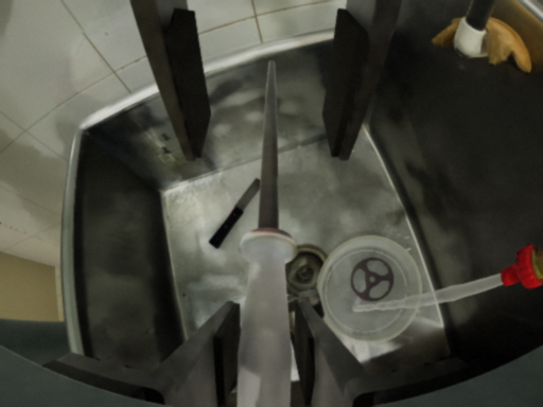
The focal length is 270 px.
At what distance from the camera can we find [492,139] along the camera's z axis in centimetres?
26.1

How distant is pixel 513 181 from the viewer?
0.24 meters

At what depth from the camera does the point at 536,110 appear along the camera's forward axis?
0.575 feet

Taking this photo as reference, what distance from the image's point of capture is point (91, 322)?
315 mm

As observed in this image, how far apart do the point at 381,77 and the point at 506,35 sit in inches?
14.64

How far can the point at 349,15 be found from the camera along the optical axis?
0.07 m

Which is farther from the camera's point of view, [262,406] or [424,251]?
[424,251]

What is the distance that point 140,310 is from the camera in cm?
45.1

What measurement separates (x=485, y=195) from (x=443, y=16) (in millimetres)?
264

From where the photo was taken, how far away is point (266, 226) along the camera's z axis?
0.14m

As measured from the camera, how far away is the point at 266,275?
0.12 meters

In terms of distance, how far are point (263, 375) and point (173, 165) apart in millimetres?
606

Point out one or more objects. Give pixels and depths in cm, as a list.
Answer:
- honing steel (264, 305): 11.0 cm
- tan sponge cloth (504, 49): 15.6 cm
- black handled knife (252, 192): 66.0 cm
- dark wheel plate (362, 296): 53.4 cm

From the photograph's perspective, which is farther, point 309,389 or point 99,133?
point 99,133

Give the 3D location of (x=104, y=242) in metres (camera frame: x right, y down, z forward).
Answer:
(-0.301, 0.070, 0.415)

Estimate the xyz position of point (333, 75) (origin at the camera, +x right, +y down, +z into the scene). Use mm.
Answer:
(24, -49, 92)

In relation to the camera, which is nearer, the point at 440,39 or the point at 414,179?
the point at 440,39

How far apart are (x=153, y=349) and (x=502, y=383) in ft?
1.82
